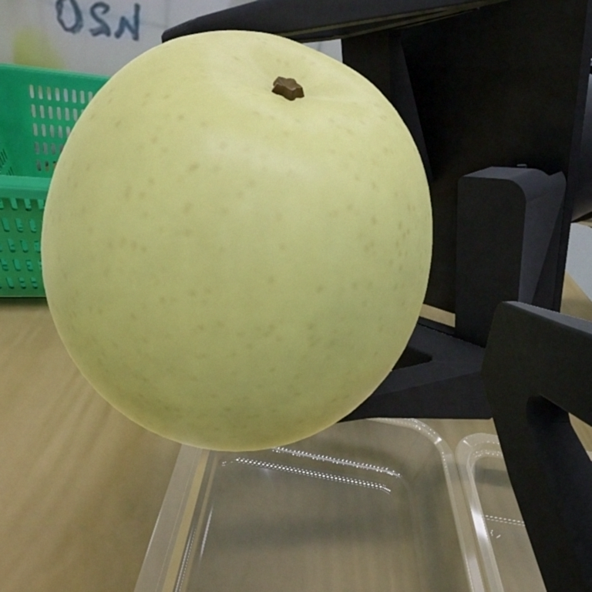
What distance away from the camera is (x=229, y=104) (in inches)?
2.43

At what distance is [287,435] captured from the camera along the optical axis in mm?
81

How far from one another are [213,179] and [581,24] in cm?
11.3

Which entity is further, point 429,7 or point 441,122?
point 441,122

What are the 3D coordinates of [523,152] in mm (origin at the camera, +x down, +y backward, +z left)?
(-42, -138, -67)

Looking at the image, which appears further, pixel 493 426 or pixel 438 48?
pixel 493 426

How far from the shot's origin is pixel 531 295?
14.4 cm

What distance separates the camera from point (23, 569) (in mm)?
204

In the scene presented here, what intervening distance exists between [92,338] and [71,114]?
47.3 centimetres

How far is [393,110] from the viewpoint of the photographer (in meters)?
0.08

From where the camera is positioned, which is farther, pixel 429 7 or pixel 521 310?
pixel 429 7

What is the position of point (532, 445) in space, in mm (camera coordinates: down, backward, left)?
(19, -61, -31)

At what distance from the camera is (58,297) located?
0.07 metres

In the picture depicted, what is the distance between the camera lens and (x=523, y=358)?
63 mm

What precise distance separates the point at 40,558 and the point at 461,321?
20.6 centimetres

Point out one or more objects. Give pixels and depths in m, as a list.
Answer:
- yellow pear (206, 267): 0.060 m

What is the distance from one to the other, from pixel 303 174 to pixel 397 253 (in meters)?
0.02

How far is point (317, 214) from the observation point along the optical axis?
0.199 feet
